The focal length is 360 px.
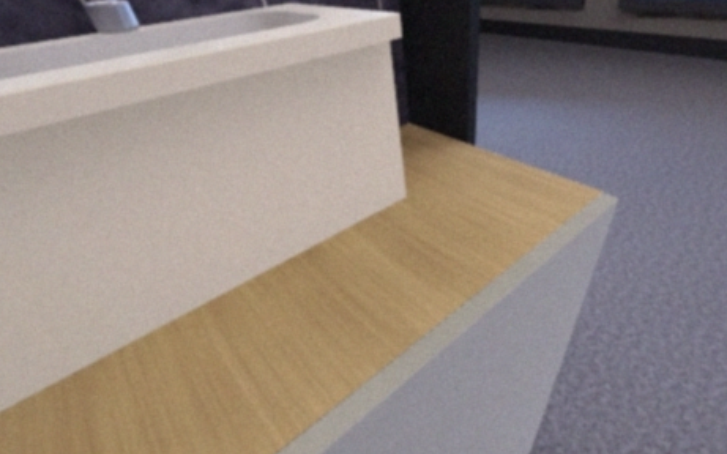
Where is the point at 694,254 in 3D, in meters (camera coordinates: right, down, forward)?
(0.850, 0.074, 0.752)

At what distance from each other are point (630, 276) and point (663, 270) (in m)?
0.088

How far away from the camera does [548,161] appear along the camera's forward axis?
1244mm

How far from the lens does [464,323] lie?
0.546 ft

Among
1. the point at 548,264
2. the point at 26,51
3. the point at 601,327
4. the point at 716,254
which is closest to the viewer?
the point at 548,264

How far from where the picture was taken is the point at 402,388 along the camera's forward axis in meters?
0.150

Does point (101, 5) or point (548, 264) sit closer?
point (548, 264)

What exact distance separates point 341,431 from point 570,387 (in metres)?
0.624

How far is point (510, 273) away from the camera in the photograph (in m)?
0.188

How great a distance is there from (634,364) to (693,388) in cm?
9.6

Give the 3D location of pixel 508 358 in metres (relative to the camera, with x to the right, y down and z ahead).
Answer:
(0.105, 0.093, 0.222)

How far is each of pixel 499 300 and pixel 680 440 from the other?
1.998ft

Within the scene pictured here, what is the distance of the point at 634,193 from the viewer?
39.33 inches

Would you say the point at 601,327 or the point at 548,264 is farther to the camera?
the point at 601,327

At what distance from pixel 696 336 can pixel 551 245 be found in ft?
2.343

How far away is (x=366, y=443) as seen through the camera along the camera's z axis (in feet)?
0.494

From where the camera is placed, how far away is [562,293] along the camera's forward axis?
23.5 cm

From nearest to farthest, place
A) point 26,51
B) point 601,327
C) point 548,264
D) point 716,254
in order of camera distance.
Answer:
point 548,264 → point 26,51 → point 601,327 → point 716,254

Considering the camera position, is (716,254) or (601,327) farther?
(716,254)

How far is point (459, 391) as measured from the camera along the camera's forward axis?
7.56 inches

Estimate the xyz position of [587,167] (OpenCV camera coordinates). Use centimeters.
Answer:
(82.1, -19.6, 116.4)

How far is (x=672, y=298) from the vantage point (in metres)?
0.665

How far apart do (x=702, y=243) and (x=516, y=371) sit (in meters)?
0.941
